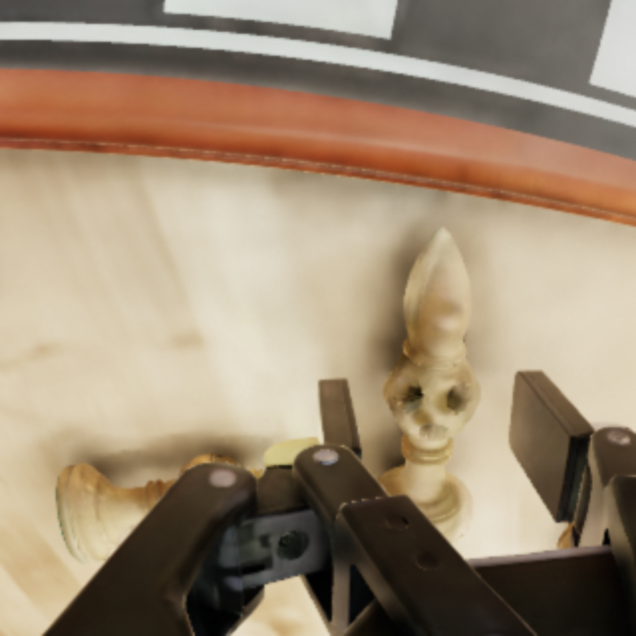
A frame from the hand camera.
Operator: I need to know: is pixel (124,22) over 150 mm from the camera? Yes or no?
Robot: no
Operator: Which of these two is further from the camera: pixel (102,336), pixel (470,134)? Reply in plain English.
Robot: Pixel (102,336) is deeper.
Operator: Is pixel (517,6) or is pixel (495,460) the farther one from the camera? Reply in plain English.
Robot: Looks like pixel (495,460).
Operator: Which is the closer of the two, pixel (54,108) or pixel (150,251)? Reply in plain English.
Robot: Pixel (54,108) is nearer the lens.
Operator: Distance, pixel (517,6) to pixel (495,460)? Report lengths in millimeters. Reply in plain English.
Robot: I get 134 mm.
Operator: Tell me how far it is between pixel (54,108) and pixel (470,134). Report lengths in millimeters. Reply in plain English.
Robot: I get 78 mm.
